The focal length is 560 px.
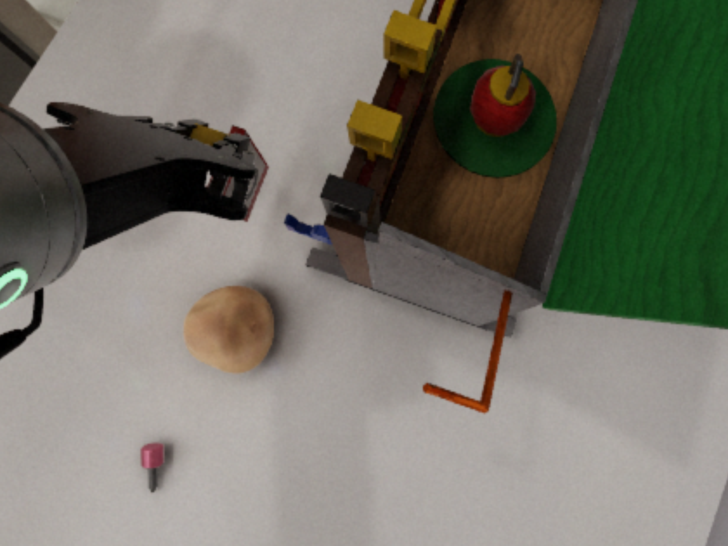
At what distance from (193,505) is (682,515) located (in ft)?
1.134

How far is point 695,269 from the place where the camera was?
6.69 inches

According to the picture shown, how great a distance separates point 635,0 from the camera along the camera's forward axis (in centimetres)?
24.9

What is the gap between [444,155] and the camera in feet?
1.029

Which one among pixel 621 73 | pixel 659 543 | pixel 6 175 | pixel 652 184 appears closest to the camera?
pixel 6 175

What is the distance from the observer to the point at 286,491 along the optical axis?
39.9 centimetres

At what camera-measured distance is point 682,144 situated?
194 millimetres

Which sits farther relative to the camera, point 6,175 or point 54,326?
point 54,326

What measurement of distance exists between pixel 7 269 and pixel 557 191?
0.219 meters

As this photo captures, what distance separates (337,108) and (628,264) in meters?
0.297

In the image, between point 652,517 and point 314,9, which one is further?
point 314,9

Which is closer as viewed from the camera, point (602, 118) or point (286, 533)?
point (602, 118)

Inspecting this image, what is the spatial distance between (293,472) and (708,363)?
12.49 inches

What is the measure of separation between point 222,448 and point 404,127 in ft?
0.884

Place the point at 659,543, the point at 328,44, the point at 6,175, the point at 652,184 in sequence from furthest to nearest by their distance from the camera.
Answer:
1. the point at 328,44
2. the point at 659,543
3. the point at 652,184
4. the point at 6,175

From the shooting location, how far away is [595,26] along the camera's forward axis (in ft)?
1.049

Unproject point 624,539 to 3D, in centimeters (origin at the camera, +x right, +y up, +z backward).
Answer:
(18.8, -19.1, -38.2)

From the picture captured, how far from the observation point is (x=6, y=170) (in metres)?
0.147

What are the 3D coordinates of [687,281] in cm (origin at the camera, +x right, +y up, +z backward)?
(10.7, -0.3, -17.1)

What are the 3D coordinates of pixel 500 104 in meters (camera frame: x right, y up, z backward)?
(0.070, 0.086, -0.276)

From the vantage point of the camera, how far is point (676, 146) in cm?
19.6

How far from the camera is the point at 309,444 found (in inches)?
15.85

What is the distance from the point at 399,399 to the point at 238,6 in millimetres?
330
